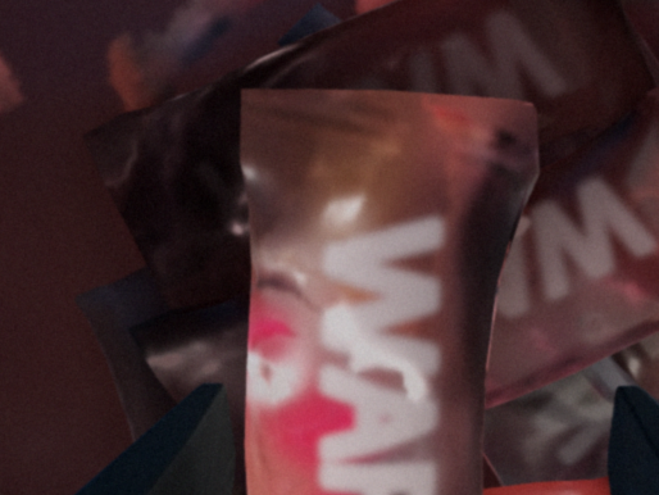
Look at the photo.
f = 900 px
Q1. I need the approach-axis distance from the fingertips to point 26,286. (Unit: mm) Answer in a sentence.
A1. Along the gripper's pointing direction, point 26,286 lies ahead of the fingertips by 27 millimetres.

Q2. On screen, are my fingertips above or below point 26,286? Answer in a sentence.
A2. In the frame, the fingertips are below point 26,286.

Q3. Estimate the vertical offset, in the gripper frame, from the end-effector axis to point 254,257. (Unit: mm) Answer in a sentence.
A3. The up/down offset of point 254,257 from the tool axis, in the gripper's own frame, is 17 millimetres up.

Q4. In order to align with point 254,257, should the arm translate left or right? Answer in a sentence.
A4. Measured against the claw, point 254,257 lies left.

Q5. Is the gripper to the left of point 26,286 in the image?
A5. no

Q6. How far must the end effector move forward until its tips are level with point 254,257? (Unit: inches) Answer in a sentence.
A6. Along the gripper's pointing direction, point 254,257 lies ahead of the fingertips by 0.4 inches.

